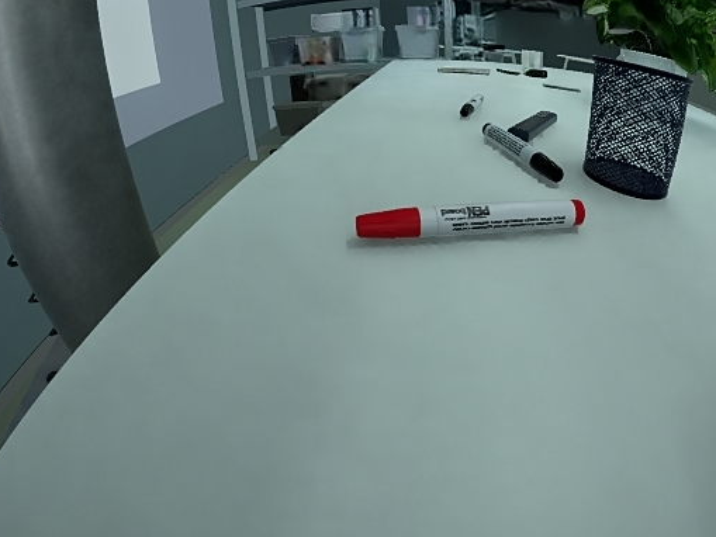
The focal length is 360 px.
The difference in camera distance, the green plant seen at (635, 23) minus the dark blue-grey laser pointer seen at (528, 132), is 5.5 centimetres.
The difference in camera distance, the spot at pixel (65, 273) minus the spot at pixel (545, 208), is 7.0 centimetres.
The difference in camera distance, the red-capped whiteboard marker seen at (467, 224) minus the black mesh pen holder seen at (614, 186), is -4.9 centimetres.
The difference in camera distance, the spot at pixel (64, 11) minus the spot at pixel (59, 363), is -33.0 centimetres.
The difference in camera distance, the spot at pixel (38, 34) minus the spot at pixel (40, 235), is -6.8 centimetres.
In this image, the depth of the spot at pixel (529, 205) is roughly 18.1 centimetres.
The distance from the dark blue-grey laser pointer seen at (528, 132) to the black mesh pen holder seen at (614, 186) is 12.0 centimetres.
